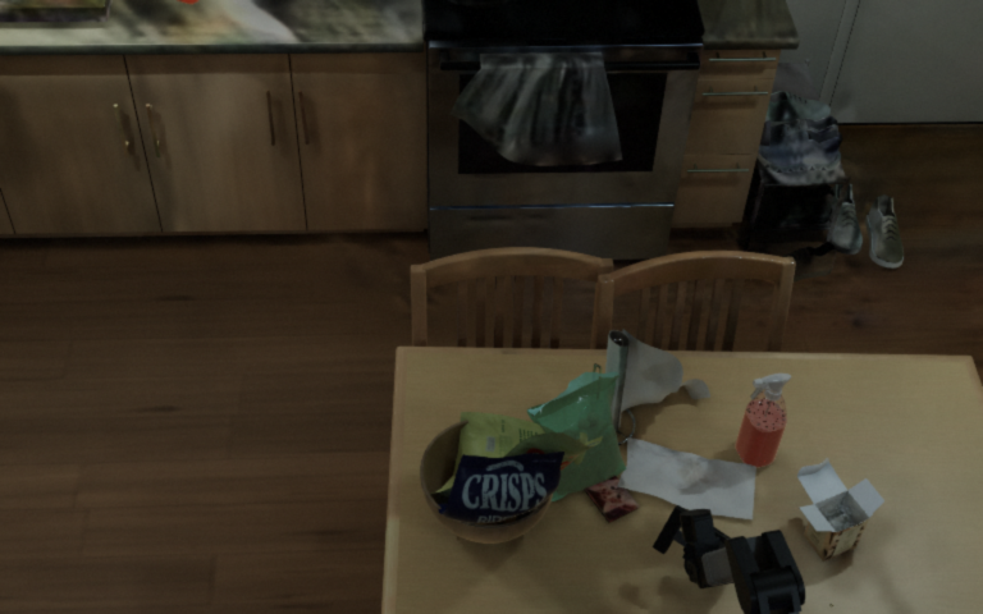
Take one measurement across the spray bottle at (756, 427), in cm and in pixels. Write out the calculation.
Actual span ~ 8.7 cm
Edges: (741, 422), (782, 436)
Span in pixels = sqrt((782 - 741)**2 + (436 - 422)**2) = 43 px
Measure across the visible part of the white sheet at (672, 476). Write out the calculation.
Actual span ~ 26.4 cm
Edges: (626, 466), (753, 494)
Span in pixels = sqrt((753 - 626)**2 + (494 - 466)**2) = 130 px
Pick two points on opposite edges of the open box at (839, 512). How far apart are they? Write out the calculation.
Actual span ~ 18.0 cm
Edges: (805, 466), (860, 539)
Span in pixels = sqrt((860 - 805)**2 + (539 - 466)**2) = 91 px
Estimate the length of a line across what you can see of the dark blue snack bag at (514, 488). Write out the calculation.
Actual span ~ 19.9 cm
Edges: (451, 490), (557, 487)
Span in pixels = sqrt((557 - 451)**2 + (490 - 487)**2) = 106 px
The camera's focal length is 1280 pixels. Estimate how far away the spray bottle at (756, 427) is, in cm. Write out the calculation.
Distance from the camera = focal length * actual span / span in pixels = 1280 * 8.7 / 43 = 259.0 cm
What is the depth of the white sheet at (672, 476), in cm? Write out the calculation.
Distance from the camera = focal length * actual span / span in pixels = 1280 * 26.4 / 130 = 259.9 cm
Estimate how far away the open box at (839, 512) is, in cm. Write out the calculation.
Distance from the camera = focal length * actual span / span in pixels = 1280 * 18.0 / 91 = 253.2 cm
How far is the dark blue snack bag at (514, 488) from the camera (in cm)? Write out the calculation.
Distance from the camera = focal length * actual span / span in pixels = 1280 * 19.9 / 106 = 240.3 cm
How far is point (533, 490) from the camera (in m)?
2.333
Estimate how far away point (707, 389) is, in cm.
275.0
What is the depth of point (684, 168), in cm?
396.1
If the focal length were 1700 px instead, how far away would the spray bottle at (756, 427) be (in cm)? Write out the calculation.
Distance from the camera = focal length * actual span / span in pixels = 1700 * 8.7 / 43 = 344.0 cm
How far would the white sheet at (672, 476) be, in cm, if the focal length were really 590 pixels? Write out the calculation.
Distance from the camera = focal length * actual span / span in pixels = 590 * 26.4 / 130 = 119.8 cm
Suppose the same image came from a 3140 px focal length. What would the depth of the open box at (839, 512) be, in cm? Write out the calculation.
Distance from the camera = focal length * actual span / span in pixels = 3140 * 18.0 / 91 = 621.1 cm
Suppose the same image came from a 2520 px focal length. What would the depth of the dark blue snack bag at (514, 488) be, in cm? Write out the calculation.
Distance from the camera = focal length * actual span / span in pixels = 2520 * 19.9 / 106 = 473.1 cm
